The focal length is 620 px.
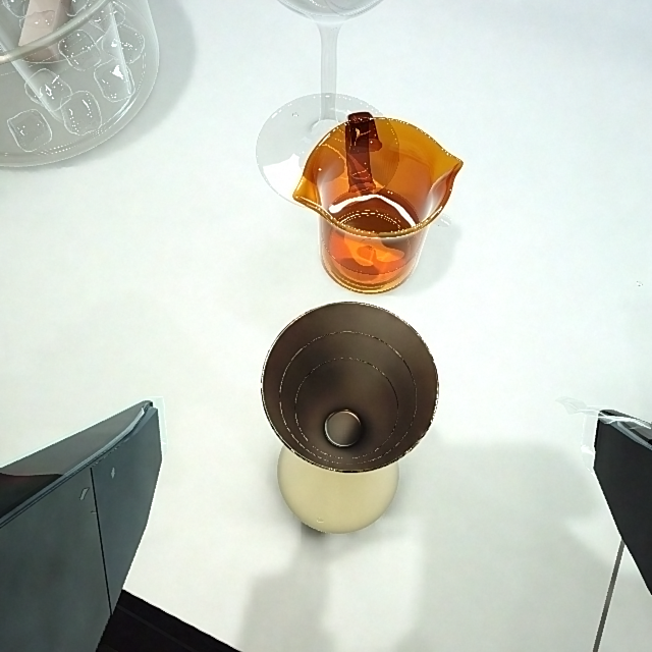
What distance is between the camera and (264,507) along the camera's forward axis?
262 mm

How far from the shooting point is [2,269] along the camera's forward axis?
30.5 cm

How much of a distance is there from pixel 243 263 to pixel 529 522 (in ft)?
0.575

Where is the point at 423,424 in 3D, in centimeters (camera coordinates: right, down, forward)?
(2.4, 2.4, 15.2)

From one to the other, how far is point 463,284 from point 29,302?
0.209m

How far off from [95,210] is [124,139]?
0.152 ft

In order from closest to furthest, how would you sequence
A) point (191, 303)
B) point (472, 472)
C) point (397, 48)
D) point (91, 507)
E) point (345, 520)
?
point (91, 507) → point (345, 520) → point (472, 472) → point (191, 303) → point (397, 48)

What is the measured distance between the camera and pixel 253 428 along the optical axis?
0.275 m

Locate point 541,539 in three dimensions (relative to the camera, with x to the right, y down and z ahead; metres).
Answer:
(0.089, 0.088, 0.257)

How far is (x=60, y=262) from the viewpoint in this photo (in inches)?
12.06

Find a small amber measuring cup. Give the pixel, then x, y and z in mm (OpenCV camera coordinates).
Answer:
(387, 211), at (29, -55, 297)

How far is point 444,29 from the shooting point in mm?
368

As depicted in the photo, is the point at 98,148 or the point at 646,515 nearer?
the point at 646,515

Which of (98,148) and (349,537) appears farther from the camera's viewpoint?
(98,148)

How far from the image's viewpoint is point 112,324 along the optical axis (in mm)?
294

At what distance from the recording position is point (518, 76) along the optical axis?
0.354 m

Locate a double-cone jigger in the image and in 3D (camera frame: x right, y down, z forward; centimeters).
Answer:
[319,399], at (-0.2, 2.3, 18.9)

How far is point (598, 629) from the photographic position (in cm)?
24.5

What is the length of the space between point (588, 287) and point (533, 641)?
6.33 inches
